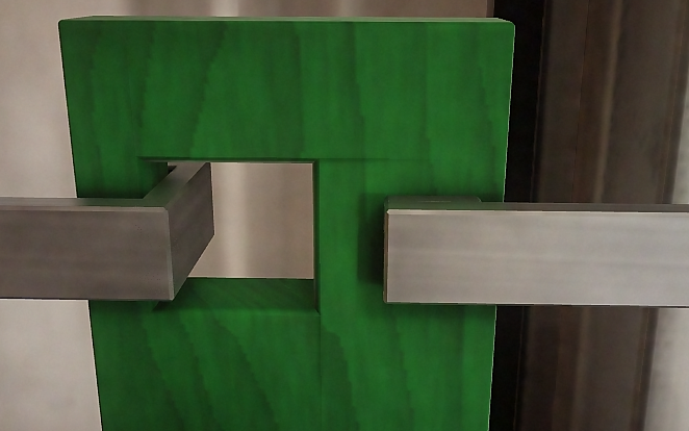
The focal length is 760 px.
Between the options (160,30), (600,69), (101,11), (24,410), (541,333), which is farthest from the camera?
(24,410)

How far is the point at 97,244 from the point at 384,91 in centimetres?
2.6

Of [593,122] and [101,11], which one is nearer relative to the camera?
[593,122]

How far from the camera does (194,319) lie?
6.8 cm

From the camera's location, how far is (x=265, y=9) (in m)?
0.523

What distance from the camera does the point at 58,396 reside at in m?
0.613

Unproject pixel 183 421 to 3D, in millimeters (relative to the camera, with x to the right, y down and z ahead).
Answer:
(-15, 19, 71)

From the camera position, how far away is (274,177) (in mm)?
552

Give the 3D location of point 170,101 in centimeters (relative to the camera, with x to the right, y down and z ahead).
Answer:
(-1.4, -0.9, 6.2)

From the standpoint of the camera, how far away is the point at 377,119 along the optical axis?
2.43 inches

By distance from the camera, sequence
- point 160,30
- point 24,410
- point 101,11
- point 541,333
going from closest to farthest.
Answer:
point 160,30 → point 541,333 → point 101,11 → point 24,410

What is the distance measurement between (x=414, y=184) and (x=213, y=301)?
0.069ft

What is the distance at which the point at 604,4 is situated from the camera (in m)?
0.172

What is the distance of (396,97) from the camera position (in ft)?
0.201

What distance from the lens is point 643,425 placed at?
15.1cm

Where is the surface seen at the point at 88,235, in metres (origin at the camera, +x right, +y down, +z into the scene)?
(-0.020, 0.002, 0.061)

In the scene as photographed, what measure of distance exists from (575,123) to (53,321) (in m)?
0.506

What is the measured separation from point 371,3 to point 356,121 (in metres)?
0.474

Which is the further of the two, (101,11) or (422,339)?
(101,11)

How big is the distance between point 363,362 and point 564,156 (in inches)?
5.48

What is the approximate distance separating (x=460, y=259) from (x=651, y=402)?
108 millimetres

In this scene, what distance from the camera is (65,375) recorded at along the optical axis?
607 mm
